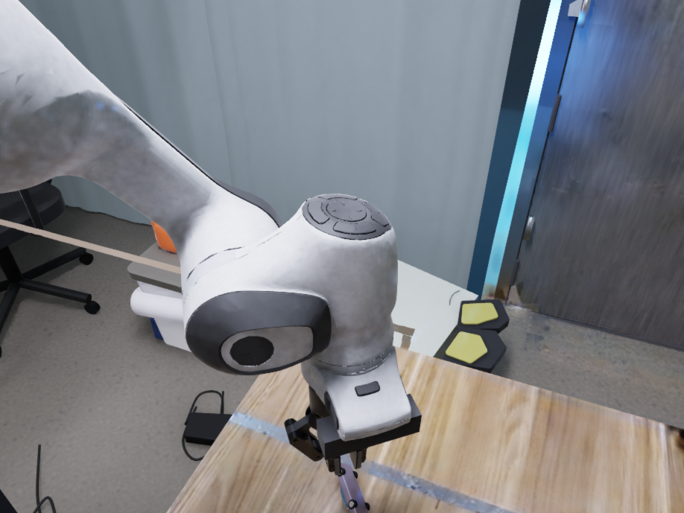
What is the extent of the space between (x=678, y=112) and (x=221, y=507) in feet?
5.477

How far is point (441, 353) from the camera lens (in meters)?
1.696

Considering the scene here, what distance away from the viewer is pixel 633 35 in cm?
151.8

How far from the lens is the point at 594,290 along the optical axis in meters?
2.032

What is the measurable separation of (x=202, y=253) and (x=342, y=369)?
153mm

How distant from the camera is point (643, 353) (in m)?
2.007

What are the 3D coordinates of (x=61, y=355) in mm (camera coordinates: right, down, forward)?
(-1056, 373, 2009)

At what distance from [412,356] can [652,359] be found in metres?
1.569

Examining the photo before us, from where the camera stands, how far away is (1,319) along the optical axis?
2.021 metres

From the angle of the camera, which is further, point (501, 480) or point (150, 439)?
point (150, 439)

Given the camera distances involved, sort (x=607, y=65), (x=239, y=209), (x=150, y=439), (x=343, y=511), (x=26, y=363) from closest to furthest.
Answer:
(x=239, y=209), (x=343, y=511), (x=607, y=65), (x=150, y=439), (x=26, y=363)

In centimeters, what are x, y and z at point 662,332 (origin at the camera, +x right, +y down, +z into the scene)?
(124.1, 29.4, 202.7)

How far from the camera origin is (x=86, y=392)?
1.869m

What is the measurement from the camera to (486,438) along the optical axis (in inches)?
28.54

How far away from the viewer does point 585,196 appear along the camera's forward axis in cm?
183.6

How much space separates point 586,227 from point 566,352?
486 millimetres
